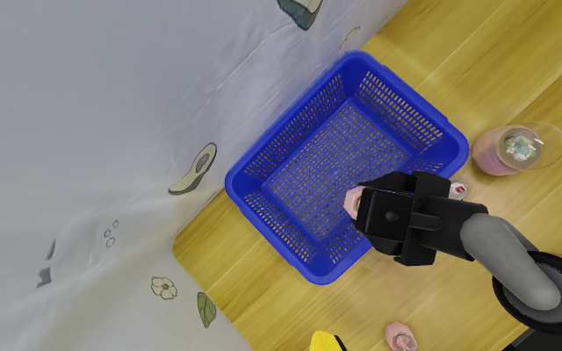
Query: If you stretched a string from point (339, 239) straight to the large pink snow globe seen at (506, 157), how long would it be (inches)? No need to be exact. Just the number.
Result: 11
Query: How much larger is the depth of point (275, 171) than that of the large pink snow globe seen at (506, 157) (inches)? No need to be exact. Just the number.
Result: 5
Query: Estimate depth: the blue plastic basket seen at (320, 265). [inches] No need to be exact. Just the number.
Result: 18
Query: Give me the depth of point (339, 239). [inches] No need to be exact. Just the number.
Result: 19
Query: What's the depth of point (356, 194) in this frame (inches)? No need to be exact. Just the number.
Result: 14
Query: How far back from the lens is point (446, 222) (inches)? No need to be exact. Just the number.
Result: 10
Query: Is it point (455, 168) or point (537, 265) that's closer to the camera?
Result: point (537, 265)
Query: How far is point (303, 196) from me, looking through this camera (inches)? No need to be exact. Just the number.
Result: 21
